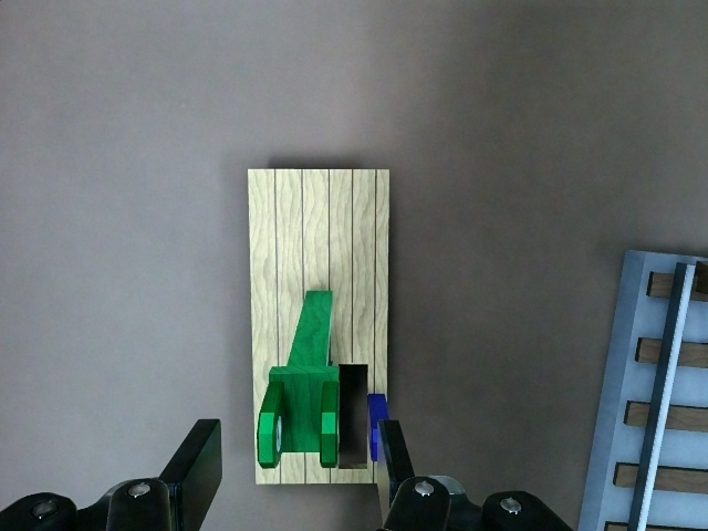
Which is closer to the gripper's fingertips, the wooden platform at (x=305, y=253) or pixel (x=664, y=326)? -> The wooden platform.
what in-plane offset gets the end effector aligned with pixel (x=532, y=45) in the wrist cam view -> 5.3 in to the right; 7.1 in up.
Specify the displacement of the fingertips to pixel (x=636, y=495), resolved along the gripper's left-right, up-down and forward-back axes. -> 8.3 in to the right; 4.5 in down; 5.7 in forward.
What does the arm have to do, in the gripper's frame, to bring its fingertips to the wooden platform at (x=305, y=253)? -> 0.3 in to the left; 2.0 in up; 5.4 in forward.
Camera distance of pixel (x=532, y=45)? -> Approx. 11.7 in.
